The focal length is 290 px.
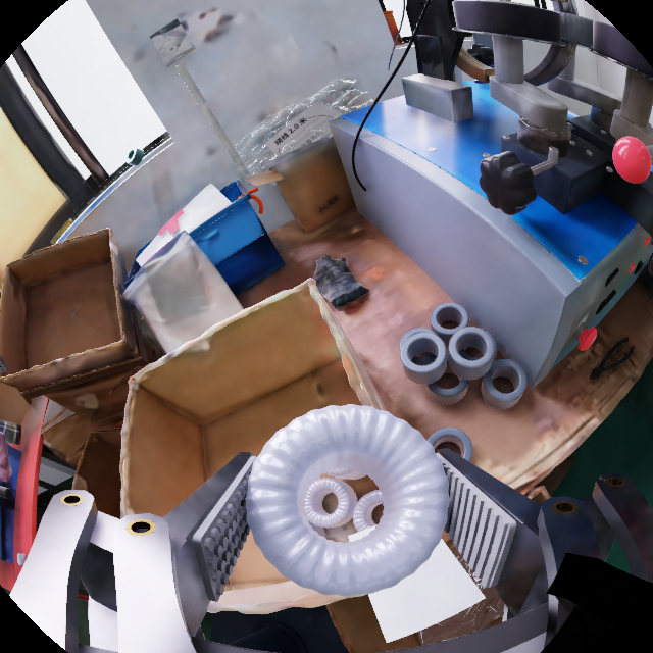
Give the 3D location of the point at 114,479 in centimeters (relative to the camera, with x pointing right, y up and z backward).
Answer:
(-58.8, -42.4, -56.4)

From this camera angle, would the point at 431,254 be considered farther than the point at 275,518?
Yes

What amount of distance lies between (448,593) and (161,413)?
0.426 metres

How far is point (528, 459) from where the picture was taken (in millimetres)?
275

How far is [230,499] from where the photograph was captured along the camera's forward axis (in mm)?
64

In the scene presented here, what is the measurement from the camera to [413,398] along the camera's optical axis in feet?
1.269

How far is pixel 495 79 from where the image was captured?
22.4 cm

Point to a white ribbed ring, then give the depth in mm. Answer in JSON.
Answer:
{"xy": [290, 460], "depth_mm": 80}

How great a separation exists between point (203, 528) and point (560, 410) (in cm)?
42.7

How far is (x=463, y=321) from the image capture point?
15.17 inches

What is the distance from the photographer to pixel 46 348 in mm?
447

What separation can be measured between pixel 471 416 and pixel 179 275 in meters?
0.547

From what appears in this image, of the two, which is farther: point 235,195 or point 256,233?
point 235,195

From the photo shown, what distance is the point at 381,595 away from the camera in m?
0.122

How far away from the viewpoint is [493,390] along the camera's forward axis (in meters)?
0.315

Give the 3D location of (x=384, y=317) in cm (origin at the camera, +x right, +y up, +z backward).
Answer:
(9.9, 1.5, -48.6)

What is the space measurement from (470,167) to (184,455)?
587 mm

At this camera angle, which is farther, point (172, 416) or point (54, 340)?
point (54, 340)
